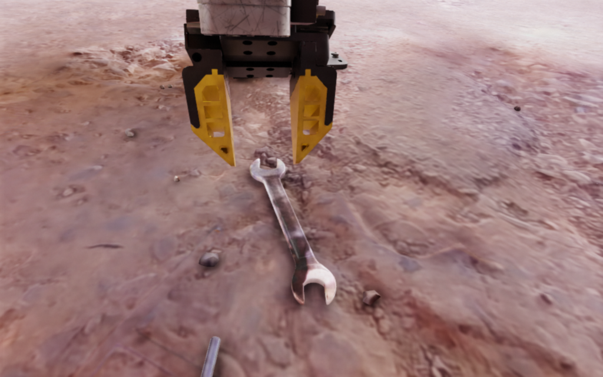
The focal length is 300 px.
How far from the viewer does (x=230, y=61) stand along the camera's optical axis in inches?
9.19

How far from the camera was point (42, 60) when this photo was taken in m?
0.492

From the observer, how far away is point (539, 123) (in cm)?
41.9

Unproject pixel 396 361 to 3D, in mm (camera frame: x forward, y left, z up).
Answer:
(179, -55, -102)

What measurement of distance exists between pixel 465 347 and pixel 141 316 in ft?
0.647

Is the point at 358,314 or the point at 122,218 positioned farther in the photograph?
the point at 122,218

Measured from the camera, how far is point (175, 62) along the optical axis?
539 millimetres

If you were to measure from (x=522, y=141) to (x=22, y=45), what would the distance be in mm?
803

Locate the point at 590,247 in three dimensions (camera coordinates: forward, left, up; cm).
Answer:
(25.7, -24.3, -4.9)

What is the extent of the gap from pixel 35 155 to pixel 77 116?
0.268 ft

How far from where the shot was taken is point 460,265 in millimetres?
226

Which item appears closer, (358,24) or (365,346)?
(365,346)

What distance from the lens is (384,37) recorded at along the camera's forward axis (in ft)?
2.216

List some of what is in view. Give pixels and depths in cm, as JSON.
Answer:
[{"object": "open-end wrench", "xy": [311, 265], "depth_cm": 21.2}]

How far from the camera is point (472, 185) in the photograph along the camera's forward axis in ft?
0.972

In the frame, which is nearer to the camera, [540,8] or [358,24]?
[358,24]

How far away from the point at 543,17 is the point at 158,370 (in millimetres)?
1451

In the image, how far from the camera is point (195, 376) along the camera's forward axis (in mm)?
165
